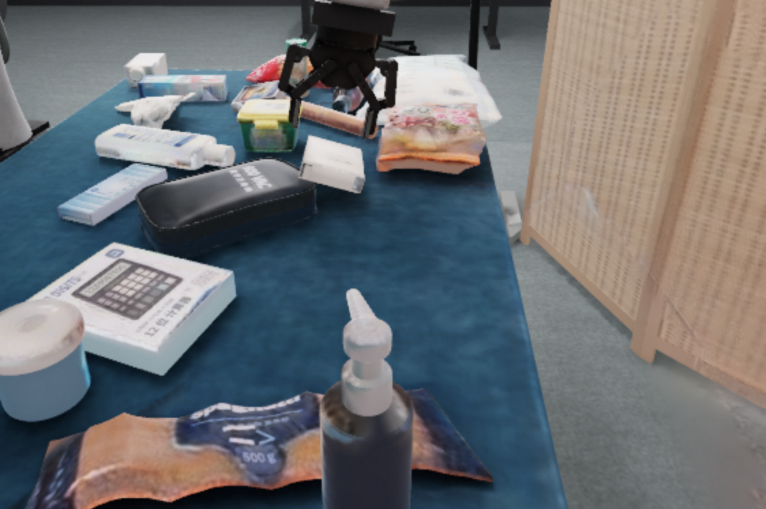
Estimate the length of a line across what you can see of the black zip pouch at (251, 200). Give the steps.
Actual size ≈ 20.8 cm
Opposite edges: (140, 228), (317, 184)
Apparent size = √((317 − 140)² + (228 − 184)²) = 182 px
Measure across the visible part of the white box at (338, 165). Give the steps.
Actual size ≈ 7.5 cm
Opposite edges: (303, 156), (363, 172)
Apparent size = √((363 − 303)² + (172 − 156)²) = 62 px
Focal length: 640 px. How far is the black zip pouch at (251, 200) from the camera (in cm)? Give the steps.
Distance = focal length × actual size ÷ apparent size = 640 × 20.8 ÷ 182 = 73.1 cm
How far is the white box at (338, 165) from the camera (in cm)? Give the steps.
Distance = focal length × actual size ÷ apparent size = 640 × 7.5 ÷ 62 = 77.4 cm
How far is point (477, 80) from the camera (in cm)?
110.5
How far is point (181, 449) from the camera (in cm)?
42.5
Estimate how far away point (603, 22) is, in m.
1.582
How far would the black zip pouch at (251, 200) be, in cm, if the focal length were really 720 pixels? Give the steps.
Distance = focal length × actual size ÷ apparent size = 720 × 20.8 ÷ 182 = 82.3 cm
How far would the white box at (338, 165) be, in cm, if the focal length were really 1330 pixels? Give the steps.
Distance = focal length × actual size ÷ apparent size = 1330 × 7.5 ÷ 62 = 160.9 cm
